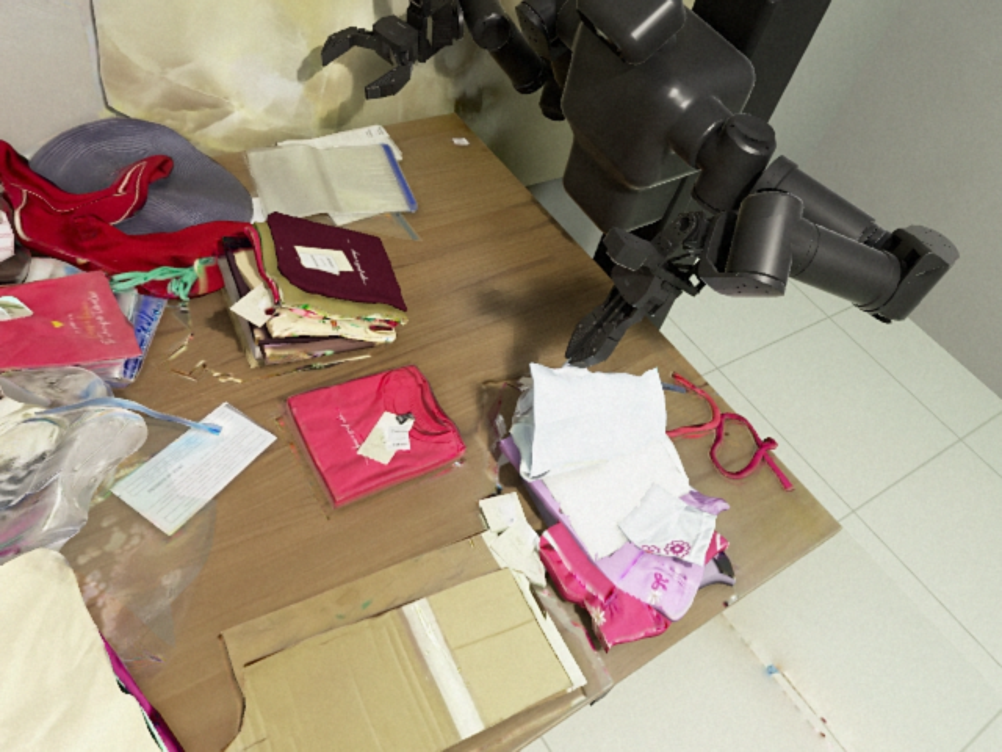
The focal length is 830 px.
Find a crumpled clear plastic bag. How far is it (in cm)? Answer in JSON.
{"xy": [121, 531], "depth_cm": 106.6}
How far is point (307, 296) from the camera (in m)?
1.265
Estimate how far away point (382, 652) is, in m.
1.069
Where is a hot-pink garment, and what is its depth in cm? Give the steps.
Position in the image: (639, 621)
Edge pixels: (513, 524), (639, 639)
Size in the image = sqrt((639 - 513)^2 + (639 - 524)^2) = 171 px
Physical size: about 23.8 cm
Distance = focal length * physical size / size in the image = 830 * 23.8 / 171 = 115.5 cm
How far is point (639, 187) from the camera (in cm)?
142.1
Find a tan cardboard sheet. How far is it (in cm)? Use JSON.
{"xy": [396, 679], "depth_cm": 105.1}
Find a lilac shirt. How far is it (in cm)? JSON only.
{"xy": [672, 585], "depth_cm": 115.1}
